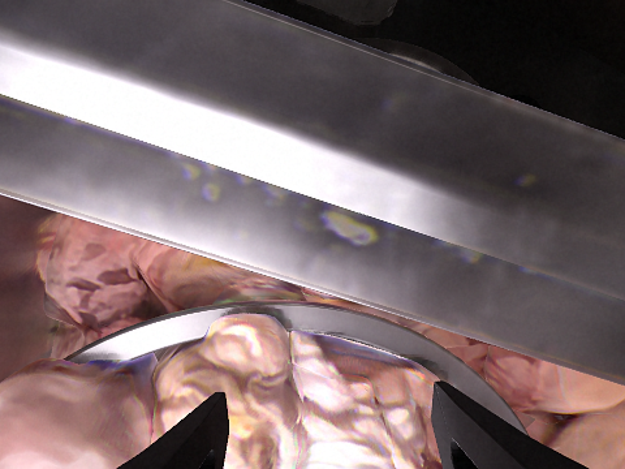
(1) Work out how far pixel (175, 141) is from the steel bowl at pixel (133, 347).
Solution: About 125 millimetres.
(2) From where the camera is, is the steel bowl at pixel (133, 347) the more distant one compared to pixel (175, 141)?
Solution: Yep.
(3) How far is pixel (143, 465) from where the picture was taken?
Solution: About 65 millimetres.
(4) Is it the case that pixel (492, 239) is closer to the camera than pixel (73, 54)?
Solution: Nope.
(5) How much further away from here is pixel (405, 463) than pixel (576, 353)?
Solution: About 56 millimetres.
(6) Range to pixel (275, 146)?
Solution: About 102 millimetres.
